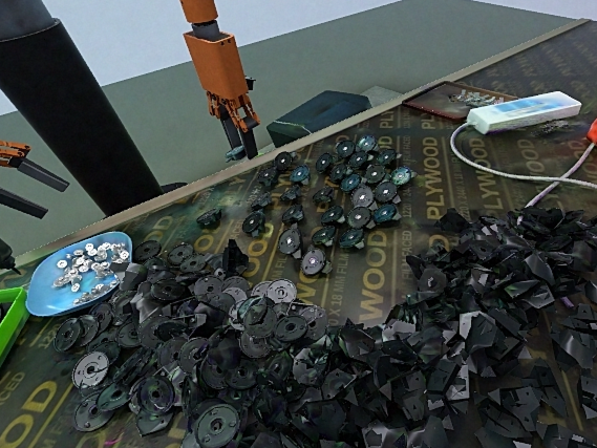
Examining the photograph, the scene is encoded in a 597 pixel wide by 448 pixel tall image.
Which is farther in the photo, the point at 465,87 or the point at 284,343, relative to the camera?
the point at 465,87

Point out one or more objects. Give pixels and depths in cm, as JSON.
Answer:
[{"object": "white power box", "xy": [496, 114], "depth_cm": 67.3}, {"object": "blue bowl", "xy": [41, 292], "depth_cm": 53.4}, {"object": "dark disc", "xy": [108, 401], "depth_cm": 40.1}]

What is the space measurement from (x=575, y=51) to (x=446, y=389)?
117.8 cm

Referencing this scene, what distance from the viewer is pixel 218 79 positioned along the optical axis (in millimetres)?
494

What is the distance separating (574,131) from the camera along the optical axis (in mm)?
636

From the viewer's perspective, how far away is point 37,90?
66.3 centimetres

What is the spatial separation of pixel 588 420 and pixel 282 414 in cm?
32.2

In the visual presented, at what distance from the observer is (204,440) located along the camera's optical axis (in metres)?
0.332

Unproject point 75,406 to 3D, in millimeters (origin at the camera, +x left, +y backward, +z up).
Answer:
(264, -420, -220)

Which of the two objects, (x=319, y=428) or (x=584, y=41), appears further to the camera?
(x=584, y=41)

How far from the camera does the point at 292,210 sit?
1.890 feet

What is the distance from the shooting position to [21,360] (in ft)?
1.566

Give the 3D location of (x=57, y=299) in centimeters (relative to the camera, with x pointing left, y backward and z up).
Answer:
(36.2, -53.5, -11.6)

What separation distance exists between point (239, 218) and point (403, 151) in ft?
1.226

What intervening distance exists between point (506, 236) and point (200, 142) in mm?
2131

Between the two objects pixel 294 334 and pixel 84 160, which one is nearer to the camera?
pixel 294 334

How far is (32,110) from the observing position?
0.689 m

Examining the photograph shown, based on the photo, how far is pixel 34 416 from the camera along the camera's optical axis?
0.421 meters
